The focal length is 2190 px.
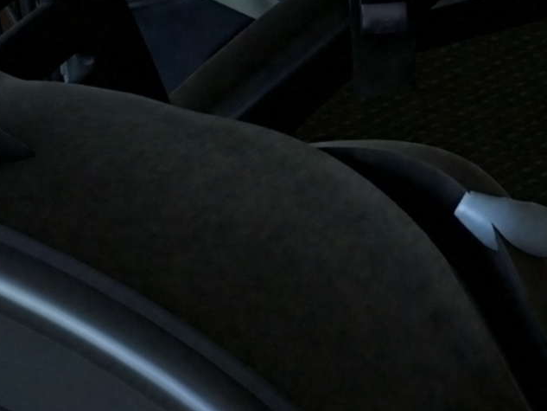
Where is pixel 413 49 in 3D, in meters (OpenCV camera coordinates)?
(0.049, -0.054, 0.762)

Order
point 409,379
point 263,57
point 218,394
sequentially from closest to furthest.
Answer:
point 218,394 < point 409,379 < point 263,57

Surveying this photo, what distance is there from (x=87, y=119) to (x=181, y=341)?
11.4 centimetres

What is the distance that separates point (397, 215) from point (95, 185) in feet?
0.188

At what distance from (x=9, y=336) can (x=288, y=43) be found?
44.3 cm

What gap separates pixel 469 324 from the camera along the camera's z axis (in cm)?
36.3

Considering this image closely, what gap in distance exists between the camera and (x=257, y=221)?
1.249ft

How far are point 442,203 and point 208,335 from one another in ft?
0.170

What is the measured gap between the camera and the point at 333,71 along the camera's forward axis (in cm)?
76.8

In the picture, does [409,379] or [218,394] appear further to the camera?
[409,379]

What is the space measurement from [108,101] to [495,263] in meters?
0.090

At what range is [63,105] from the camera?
426 mm

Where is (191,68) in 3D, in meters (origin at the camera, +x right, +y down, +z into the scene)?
(-0.039, -0.066, 1.053)

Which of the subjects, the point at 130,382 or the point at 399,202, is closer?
the point at 130,382

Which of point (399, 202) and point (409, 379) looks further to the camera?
point (399, 202)

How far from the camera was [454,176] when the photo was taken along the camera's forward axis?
14.75 inches

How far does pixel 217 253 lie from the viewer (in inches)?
14.85

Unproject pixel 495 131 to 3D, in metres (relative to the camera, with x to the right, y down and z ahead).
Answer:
(0.282, -0.094, 2.777)

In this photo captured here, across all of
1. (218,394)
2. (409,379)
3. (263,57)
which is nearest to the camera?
(218,394)

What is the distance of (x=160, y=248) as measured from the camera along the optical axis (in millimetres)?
379

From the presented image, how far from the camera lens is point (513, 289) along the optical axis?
1.230 feet

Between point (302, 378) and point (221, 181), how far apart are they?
45 mm

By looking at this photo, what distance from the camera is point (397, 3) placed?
74.2 cm
